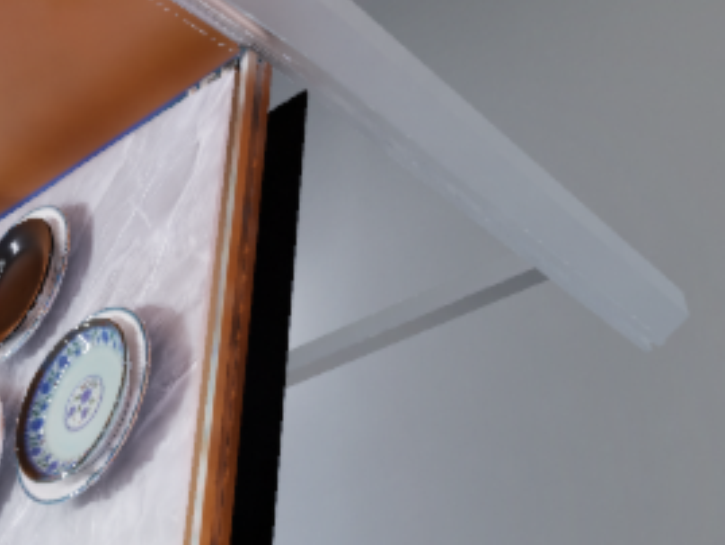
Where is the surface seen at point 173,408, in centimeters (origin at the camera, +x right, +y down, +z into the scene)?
(-15.2, 11.0, 91.7)

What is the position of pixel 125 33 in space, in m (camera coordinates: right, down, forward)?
(-0.231, -0.229, 1.155)

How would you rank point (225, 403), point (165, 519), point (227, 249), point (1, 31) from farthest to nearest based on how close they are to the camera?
1. point (1, 31)
2. point (227, 249)
3. point (225, 403)
4. point (165, 519)

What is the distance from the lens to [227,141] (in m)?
1.045

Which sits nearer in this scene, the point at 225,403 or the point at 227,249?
the point at 225,403

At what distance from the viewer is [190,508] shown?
2.802ft

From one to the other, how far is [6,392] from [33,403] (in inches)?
4.01

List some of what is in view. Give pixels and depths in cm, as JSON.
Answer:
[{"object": "pale green patterned plate", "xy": [84, 414], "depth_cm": 98.0}]

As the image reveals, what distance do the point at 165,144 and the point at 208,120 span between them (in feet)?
0.194

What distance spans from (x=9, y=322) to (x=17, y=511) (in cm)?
22.4

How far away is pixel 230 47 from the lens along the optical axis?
116.2 cm

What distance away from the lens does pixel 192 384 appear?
3.004 ft

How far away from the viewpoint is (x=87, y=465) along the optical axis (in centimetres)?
94.9

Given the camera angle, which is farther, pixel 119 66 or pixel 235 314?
pixel 119 66

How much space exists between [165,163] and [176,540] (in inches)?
15.65

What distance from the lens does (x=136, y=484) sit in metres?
0.904

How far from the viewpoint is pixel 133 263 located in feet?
3.466

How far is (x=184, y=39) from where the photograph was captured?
1157 mm
